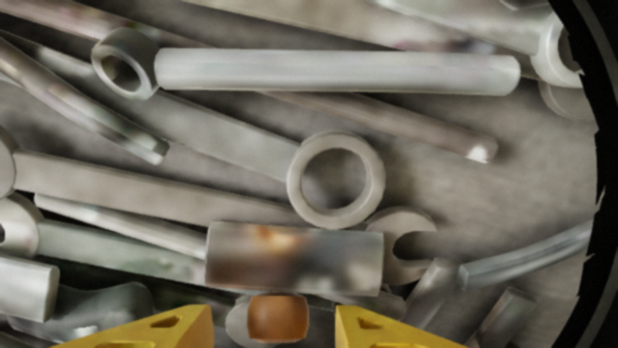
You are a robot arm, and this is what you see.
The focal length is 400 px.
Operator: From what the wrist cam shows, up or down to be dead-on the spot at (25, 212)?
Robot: Move up in the image.
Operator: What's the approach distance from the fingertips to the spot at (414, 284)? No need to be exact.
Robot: Close to 0.02 metres.
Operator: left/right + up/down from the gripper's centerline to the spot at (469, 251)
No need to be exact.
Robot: I'd say 0.06 metres to the right and 0.01 metres up.
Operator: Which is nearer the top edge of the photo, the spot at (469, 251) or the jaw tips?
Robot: The spot at (469, 251) is nearer the top of the photo than the jaw tips.
